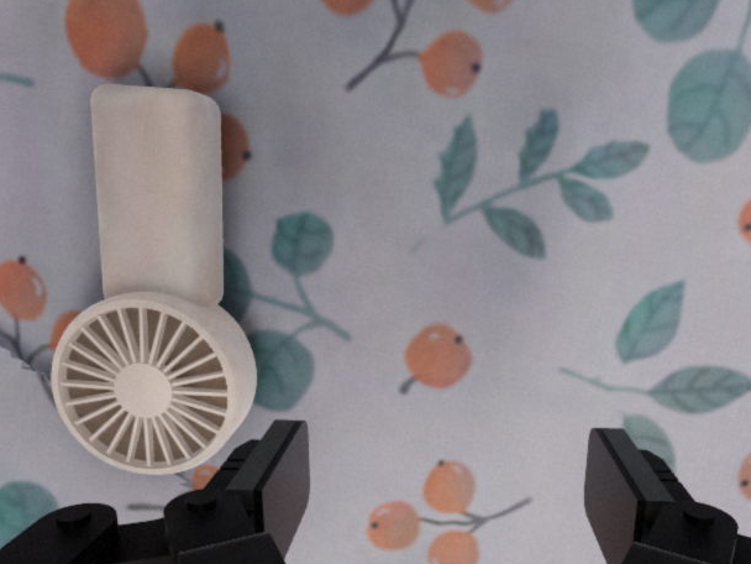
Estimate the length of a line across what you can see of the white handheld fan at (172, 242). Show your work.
Real span ≈ 12.6 cm
Endpoints: (139, 473), (195, 91)
Span in pixels = √((195 - 139)² + (473 - 91)²) = 386 px
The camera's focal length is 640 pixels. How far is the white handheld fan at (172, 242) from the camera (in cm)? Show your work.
Distance = focal length · real span / span in pixels = 640 · 12.6 / 386 = 20.9 cm
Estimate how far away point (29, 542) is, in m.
0.096
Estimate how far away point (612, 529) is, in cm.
12.9
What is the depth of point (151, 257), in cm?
20.7
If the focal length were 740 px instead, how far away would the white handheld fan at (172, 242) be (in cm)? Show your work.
Distance = focal length · real span / span in pixels = 740 · 12.6 / 386 = 24.2 cm
